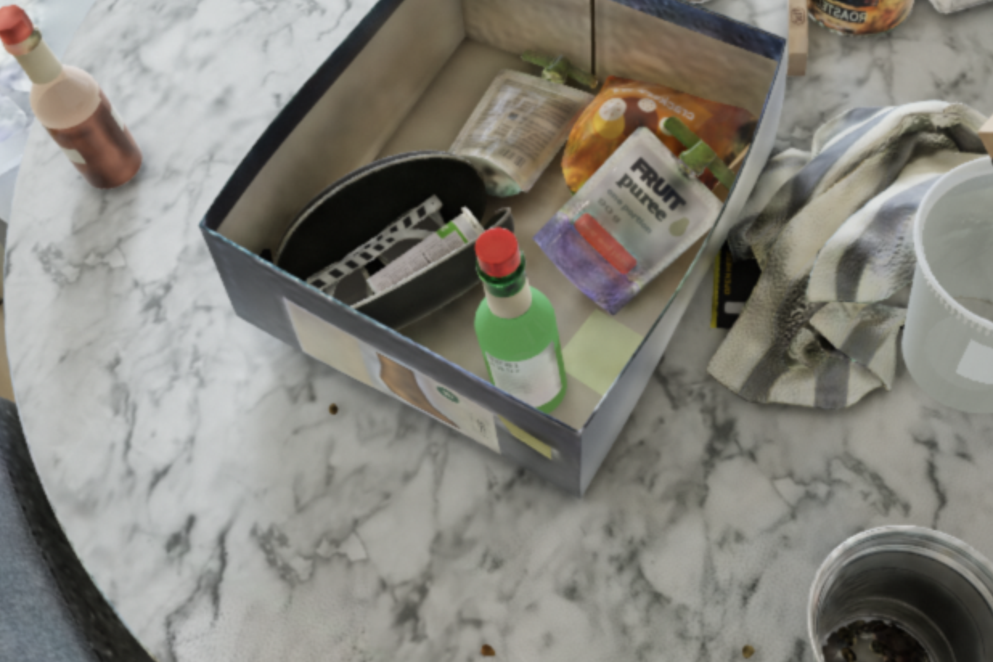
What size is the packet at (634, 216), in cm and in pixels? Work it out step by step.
Actual size ≈ 10.7 cm
Edges: (571, 281), (686, 165)
Size in the image = √((686 - 571)² + (281 - 165)²) = 163 px
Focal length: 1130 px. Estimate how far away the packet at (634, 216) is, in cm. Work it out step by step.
Distance = focal length · actual size / size in the image = 1130 · 10.7 / 163 = 74.2 cm
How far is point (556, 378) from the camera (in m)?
0.707
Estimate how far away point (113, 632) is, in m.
0.750
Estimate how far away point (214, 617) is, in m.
0.695
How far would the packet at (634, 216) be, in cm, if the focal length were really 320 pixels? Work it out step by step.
Distance = focal length · actual size / size in the image = 320 · 10.7 / 163 = 21.0 cm
